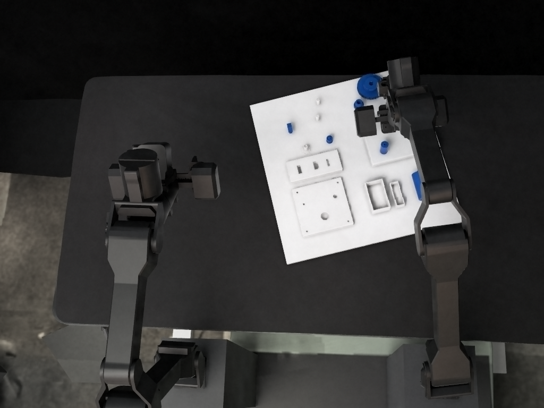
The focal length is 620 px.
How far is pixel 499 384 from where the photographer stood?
199.3cm

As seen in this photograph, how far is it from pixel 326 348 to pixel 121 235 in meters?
1.005

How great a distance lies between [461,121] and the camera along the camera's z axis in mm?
1378

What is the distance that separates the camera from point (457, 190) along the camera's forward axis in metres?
1.333

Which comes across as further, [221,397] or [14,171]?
[14,171]

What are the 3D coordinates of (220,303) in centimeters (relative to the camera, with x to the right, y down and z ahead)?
(-10.9, 21.0, 131.6)

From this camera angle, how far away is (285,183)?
137.2 cm

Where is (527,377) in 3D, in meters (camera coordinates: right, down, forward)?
(0.815, 0.554, 1.990)

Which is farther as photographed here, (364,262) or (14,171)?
(14,171)

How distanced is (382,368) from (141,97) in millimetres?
967

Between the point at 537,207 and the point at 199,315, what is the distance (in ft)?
2.442

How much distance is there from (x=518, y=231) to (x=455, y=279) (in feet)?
1.151

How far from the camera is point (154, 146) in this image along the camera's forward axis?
38.83 inches

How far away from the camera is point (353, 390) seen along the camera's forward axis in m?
1.711

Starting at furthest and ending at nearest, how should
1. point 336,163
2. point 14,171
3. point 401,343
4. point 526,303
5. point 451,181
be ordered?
1. point 14,171
2. point 401,343
3. point 336,163
4. point 526,303
5. point 451,181

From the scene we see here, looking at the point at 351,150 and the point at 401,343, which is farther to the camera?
the point at 401,343

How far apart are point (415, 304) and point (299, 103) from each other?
51.5 cm

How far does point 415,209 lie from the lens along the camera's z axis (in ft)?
4.341

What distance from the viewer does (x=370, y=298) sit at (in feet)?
4.217

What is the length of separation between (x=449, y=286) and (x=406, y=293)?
257 millimetres

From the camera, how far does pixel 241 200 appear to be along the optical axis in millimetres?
1379

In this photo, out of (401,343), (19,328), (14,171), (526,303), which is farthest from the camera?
(14,171)

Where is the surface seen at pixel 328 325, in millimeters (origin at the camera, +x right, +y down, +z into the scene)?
(116, 249, 1278)
